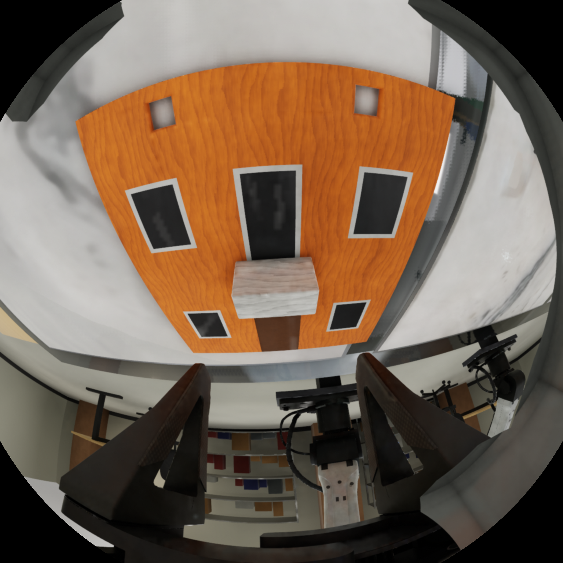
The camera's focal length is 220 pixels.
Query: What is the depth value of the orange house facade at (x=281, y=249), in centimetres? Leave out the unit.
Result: 12.8
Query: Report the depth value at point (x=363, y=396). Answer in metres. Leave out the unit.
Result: 0.087
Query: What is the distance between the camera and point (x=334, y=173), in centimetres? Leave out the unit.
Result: 9.6
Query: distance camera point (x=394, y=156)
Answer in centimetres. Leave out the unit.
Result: 8.8
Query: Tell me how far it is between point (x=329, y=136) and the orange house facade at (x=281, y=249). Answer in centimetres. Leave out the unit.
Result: 6.8
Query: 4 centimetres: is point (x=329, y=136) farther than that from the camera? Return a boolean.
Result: True
